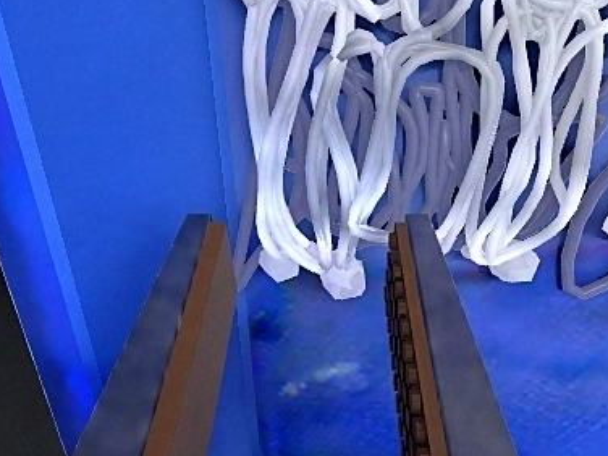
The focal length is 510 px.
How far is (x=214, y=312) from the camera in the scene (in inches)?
3.42

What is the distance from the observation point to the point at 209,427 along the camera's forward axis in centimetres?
8.5

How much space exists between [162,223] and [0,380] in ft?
1.254

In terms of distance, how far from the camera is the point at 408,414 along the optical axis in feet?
0.239

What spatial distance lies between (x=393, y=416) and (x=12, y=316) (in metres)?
0.312

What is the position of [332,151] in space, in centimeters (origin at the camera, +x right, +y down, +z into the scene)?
(1.0, -2.5, 16.3)

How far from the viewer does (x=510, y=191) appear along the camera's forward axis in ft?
0.530

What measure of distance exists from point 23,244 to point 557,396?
0.213m

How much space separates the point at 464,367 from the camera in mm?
69

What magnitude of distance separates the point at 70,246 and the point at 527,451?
223mm

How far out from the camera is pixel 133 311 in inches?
5.51

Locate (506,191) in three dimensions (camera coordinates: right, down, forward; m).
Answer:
(0.066, -0.012, 0.162)

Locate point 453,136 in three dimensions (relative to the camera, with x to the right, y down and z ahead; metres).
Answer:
(0.050, -0.031, 0.164)

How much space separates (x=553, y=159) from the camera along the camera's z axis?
0.526 feet

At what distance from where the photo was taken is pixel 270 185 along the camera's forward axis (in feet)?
0.564

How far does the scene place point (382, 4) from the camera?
14.7cm
